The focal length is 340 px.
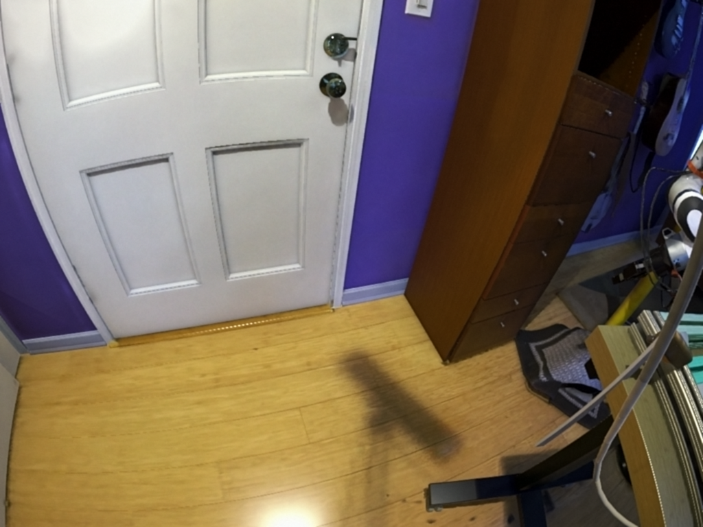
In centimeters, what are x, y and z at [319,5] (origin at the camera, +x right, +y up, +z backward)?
(-7.8, 63.2, -66.6)

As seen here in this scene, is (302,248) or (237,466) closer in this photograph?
(237,466)

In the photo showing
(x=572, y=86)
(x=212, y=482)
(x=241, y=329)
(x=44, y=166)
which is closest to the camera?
(x=572, y=86)

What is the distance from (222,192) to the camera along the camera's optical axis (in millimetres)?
946

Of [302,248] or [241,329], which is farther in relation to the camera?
[241,329]

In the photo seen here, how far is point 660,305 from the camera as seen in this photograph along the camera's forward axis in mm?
1666

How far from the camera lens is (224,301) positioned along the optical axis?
4.002 feet

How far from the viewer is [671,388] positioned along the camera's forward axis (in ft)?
0.792

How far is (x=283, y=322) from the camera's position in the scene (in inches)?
53.19

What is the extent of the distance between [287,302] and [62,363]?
1037 mm

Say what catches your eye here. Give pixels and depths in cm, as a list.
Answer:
- tall cabinet (518,155): 77.6 cm
- big guitar (664,108): 111.4 cm

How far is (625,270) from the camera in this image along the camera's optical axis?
0.666 metres

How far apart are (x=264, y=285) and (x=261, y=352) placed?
0.255 meters

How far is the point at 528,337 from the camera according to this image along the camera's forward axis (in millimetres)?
1388

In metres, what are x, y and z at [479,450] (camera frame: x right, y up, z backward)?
(0.446, -0.651, -1.004)

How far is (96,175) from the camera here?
74.7 centimetres

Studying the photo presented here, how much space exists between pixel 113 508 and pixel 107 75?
1.248 metres

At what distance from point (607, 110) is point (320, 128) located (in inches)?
31.31
